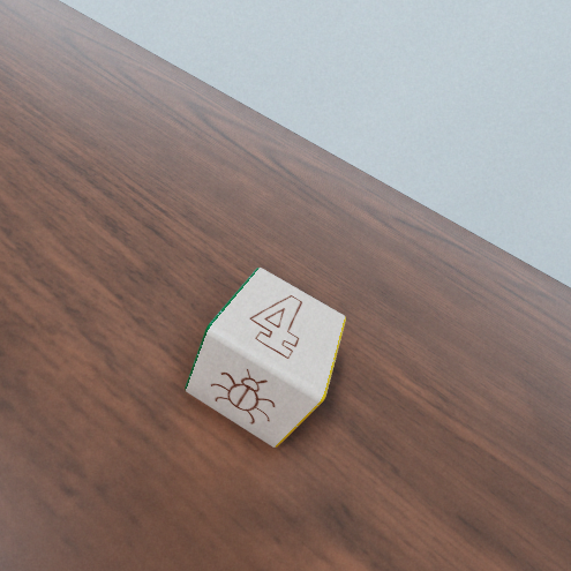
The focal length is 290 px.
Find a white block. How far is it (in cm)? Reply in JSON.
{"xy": [275, 348], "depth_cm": 6.7}
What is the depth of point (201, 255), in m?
0.129
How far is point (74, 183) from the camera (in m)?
0.134
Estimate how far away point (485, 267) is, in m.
0.253
